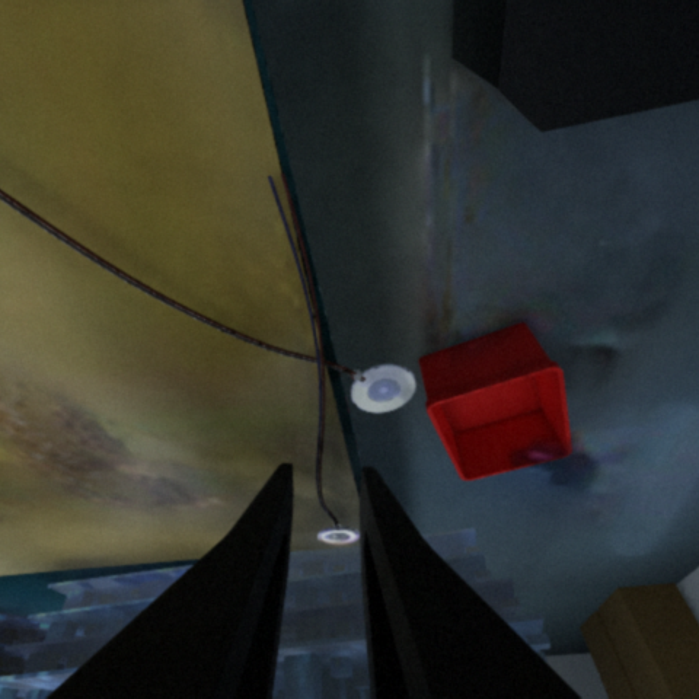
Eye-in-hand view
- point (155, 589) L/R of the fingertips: left
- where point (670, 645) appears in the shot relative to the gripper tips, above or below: below
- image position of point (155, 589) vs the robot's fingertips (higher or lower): lower
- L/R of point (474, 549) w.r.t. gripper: right
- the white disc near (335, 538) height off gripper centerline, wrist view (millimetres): down: 55
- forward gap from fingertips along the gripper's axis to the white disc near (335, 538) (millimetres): 26
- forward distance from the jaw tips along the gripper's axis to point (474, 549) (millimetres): 34
